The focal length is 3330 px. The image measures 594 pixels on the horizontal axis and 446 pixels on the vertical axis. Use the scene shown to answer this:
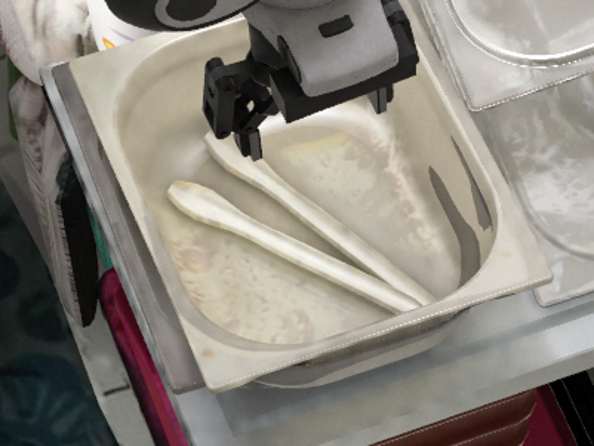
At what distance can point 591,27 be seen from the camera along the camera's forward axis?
251.0cm

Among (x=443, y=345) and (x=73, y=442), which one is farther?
(x=73, y=442)

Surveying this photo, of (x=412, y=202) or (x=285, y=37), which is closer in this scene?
(x=285, y=37)

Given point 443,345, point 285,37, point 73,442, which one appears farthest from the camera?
point 73,442

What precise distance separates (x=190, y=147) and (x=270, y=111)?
0.395 m

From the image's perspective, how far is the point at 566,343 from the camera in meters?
2.507

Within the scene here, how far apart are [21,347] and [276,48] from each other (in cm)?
148.8

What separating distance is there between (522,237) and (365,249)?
151 mm

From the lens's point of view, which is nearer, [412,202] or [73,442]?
[412,202]

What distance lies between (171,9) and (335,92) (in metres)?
0.144

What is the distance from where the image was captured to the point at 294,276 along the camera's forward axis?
2528mm

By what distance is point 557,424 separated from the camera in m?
2.909

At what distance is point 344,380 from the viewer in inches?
98.96

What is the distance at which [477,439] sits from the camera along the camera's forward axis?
110.41 inches

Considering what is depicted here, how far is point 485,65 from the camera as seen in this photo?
2510mm

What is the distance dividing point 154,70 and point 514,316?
0.333 meters

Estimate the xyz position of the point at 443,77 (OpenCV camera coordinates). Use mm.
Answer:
(110, -109, 2516)

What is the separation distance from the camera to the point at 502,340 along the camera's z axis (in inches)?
99.04

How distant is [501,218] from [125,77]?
0.313 meters

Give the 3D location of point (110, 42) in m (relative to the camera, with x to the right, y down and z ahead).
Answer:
(-0.147, -0.142, 2.624)

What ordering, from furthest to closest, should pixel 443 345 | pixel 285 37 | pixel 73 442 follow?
pixel 73 442
pixel 443 345
pixel 285 37

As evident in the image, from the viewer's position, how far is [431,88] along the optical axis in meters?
2.525

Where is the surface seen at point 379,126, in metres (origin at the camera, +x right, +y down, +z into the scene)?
(0.065, -0.075, 2.606)
